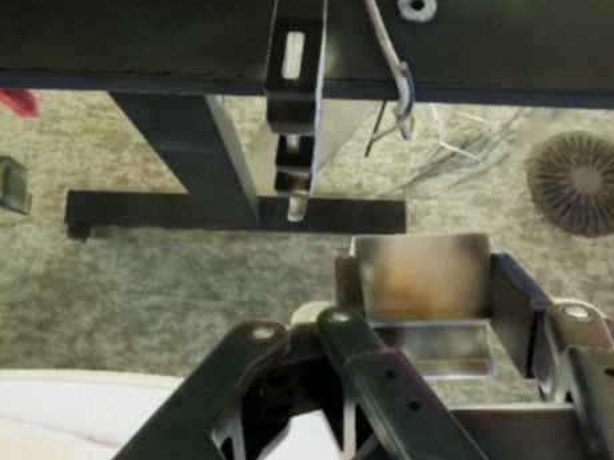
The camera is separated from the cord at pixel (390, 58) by 22.6 cm.
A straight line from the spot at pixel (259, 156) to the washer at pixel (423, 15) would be 77.1 cm long.
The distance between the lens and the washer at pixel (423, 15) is 25.0 cm.
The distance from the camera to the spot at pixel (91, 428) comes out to 23.6 cm.
